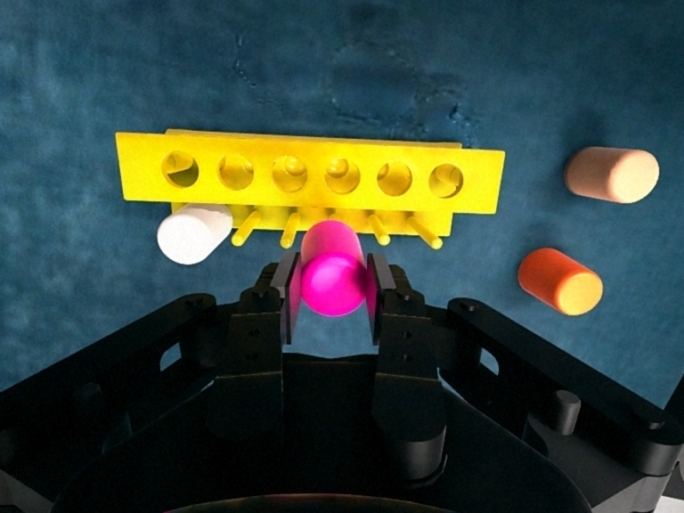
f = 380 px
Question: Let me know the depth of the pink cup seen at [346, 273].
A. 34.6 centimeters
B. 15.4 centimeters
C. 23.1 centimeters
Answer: B. 15.4 centimeters

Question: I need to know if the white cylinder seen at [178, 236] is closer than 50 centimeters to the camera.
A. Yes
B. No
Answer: A. Yes

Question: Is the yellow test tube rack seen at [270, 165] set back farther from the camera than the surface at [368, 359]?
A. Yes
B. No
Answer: A. Yes

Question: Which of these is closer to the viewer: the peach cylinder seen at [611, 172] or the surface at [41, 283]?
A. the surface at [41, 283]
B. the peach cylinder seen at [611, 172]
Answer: B. the peach cylinder seen at [611, 172]

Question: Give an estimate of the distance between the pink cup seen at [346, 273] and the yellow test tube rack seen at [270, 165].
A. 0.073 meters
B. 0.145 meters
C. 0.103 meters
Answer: C. 0.103 meters

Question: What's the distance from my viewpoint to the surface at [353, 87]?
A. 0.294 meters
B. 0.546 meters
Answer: A. 0.294 meters

